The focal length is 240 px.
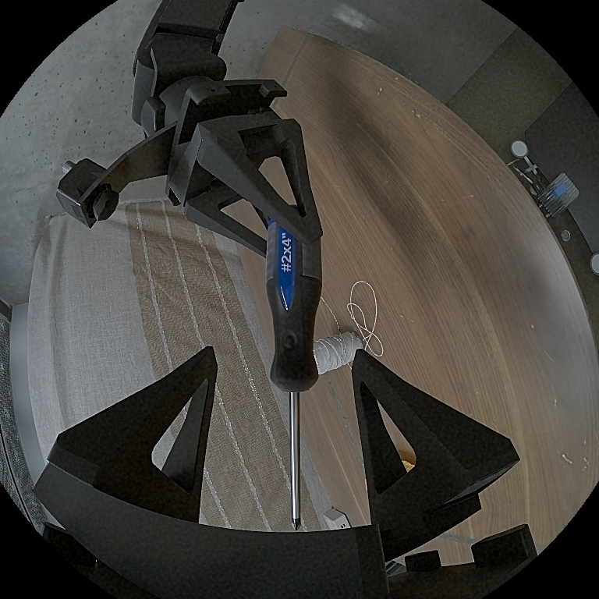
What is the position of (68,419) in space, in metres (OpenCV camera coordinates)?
(-0.647, 0.335, 0.390)

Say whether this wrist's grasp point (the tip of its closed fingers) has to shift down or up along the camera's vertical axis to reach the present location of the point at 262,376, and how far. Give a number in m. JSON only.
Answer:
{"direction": "down", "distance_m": 0.209}

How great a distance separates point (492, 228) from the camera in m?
0.185

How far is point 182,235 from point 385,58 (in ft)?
3.373

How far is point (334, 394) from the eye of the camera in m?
0.483

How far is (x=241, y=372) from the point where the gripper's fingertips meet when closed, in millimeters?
635

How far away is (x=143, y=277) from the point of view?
0.676m

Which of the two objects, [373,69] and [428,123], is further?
[373,69]

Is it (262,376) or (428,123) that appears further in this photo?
(262,376)

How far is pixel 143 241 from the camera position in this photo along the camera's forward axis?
72.0cm

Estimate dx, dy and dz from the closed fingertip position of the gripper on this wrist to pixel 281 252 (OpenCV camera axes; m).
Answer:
(-0.003, -0.053, 0.026)

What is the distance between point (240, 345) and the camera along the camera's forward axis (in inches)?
28.47

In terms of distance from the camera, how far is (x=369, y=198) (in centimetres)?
32.2

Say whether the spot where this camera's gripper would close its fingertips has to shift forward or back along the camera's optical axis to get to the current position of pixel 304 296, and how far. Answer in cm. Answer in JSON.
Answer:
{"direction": "forward", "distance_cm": 2.2}

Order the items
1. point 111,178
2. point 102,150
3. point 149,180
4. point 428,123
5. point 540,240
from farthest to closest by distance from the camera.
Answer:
point 149,180 > point 102,150 > point 428,123 > point 540,240 > point 111,178

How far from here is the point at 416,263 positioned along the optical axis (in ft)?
0.912

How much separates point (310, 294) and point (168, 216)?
90.3 centimetres

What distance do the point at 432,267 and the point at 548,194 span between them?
0.551m

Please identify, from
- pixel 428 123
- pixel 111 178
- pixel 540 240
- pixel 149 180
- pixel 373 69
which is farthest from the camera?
pixel 149 180

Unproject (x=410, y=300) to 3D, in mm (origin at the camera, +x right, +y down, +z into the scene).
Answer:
(147, 2, 296)

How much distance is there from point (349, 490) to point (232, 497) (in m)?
0.325

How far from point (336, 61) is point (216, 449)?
0.942 meters

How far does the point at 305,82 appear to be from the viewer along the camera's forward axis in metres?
0.368

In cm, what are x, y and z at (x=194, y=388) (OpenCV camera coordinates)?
(-3.8, 3.2, 7.7)

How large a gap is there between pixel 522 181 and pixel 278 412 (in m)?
1.276

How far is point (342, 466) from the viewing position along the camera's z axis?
1.638ft
